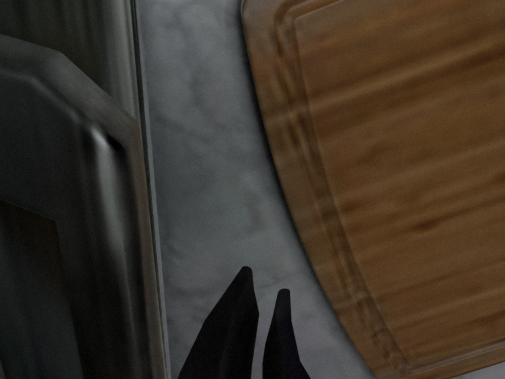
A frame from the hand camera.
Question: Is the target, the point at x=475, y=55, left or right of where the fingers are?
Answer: right

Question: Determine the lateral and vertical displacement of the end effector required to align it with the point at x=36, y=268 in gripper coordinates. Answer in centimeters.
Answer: left 6.8 centimeters, then down 3.4 centimeters

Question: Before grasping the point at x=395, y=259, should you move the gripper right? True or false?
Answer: true

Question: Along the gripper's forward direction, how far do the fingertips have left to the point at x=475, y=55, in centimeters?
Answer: roughly 21.2 centimeters

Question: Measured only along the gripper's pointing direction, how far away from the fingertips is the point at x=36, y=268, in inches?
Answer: roughly 2.6 inches

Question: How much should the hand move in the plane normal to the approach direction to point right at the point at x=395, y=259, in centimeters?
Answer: right 8.8 centimeters, then down 12.5 centimeters

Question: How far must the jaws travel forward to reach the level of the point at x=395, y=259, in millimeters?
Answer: roughly 212 millimeters

